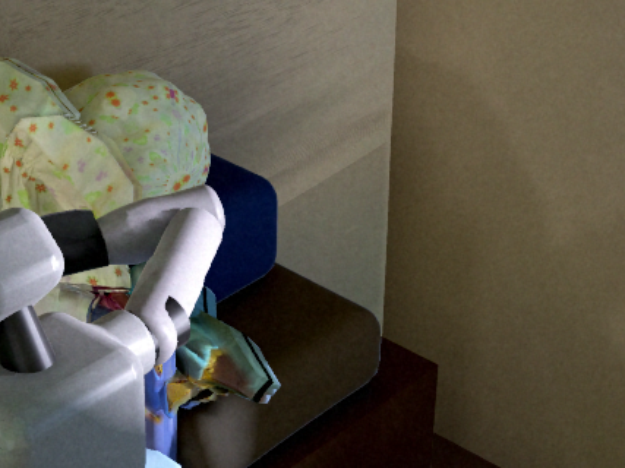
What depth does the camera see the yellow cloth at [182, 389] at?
about 2.96 m
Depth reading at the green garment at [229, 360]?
about 2.95 m
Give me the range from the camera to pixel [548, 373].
about 4.01 m
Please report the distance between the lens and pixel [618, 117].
about 3.61 m
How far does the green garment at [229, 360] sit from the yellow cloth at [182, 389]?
about 0.09 m
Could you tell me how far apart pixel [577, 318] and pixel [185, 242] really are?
about 1.44 m
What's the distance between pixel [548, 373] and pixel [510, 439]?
about 0.24 m
